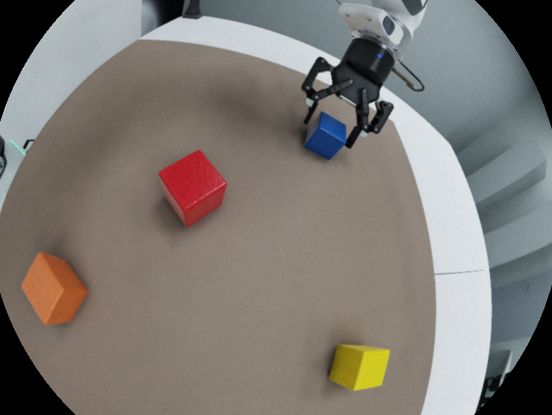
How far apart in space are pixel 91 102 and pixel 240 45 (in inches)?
15.59

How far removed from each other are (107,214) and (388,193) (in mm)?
446

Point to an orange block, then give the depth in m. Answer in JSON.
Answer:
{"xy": [70, 297], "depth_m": 0.095}

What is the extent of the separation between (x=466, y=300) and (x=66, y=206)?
897mm

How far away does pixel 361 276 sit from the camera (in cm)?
24.8

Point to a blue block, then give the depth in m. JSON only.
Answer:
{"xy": [327, 137], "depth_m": 0.273}

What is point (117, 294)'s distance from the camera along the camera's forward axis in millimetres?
139

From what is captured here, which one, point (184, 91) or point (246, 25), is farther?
point (246, 25)

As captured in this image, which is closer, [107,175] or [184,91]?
[107,175]

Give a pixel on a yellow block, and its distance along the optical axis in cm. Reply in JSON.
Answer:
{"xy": [364, 366], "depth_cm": 14.8}

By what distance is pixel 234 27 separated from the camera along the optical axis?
463 mm

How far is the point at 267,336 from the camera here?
0.584 ft

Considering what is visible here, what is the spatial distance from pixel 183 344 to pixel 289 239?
0.17 metres

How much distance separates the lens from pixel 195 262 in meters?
0.18

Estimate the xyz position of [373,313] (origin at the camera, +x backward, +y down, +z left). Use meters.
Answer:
(-0.231, 0.151, -0.140)

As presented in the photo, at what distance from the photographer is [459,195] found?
58.1cm

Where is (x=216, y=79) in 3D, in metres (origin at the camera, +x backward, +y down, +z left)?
(-0.305, -0.238, 0.111)

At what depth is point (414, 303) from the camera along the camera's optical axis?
0.27 m

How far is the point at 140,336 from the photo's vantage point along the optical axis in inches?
5.20

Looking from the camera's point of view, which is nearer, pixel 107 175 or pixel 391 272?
pixel 107 175
